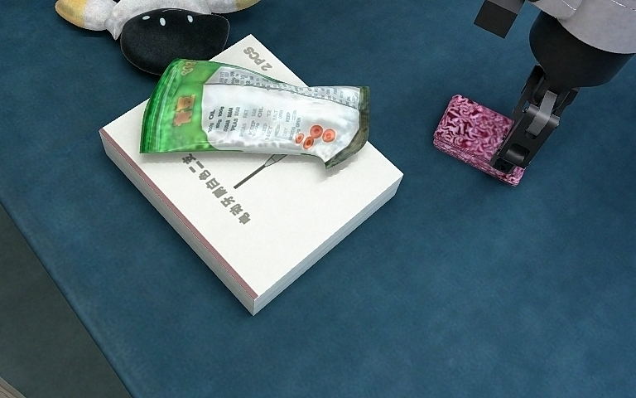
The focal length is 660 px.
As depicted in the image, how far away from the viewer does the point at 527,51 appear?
0.71m

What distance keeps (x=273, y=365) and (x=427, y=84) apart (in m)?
0.33

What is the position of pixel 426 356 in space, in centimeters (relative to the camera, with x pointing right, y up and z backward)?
(8.9, -12.8, -53.8)

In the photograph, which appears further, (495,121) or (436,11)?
(436,11)

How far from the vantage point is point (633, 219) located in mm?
623

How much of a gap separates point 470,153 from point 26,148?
1.333ft

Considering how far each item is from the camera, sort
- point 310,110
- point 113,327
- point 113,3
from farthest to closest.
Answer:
point 113,3 > point 310,110 > point 113,327

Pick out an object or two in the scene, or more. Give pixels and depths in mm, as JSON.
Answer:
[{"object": "pink marbled block", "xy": [493, 172], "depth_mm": 624}]

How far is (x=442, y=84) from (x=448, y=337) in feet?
0.87

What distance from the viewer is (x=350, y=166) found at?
0.57 metres

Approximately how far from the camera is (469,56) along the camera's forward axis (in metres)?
0.70

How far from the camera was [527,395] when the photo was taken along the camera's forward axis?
1.746ft

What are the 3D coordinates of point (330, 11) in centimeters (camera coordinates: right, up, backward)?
(1.3, 20.0, -70.6)

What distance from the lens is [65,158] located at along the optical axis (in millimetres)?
588

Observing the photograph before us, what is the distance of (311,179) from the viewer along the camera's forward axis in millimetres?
560

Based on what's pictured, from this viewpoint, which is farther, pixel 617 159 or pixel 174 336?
pixel 617 159

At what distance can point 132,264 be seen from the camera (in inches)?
21.59

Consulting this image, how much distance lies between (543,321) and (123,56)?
461 mm
